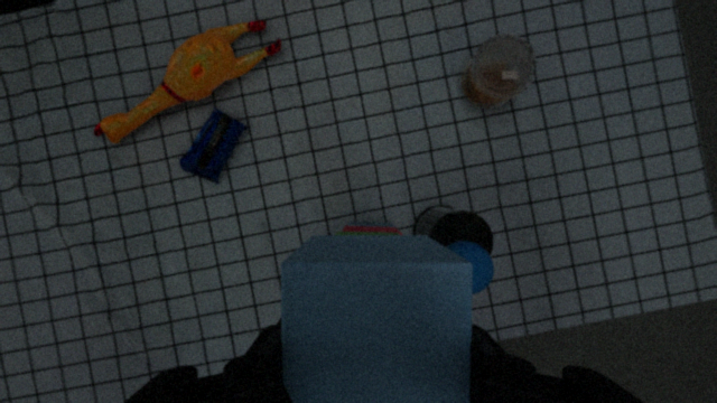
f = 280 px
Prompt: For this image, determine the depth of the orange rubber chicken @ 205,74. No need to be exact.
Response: Approx. 41 cm.

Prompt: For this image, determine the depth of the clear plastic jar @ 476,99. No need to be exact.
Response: Approx. 44 cm.

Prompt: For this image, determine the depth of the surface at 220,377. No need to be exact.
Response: Approx. 9 cm.

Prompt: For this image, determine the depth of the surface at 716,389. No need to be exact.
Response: Approx. 120 cm.

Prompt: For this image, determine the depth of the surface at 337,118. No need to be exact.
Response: Approx. 47 cm.

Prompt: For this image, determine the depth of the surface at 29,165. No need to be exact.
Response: Approx. 47 cm.

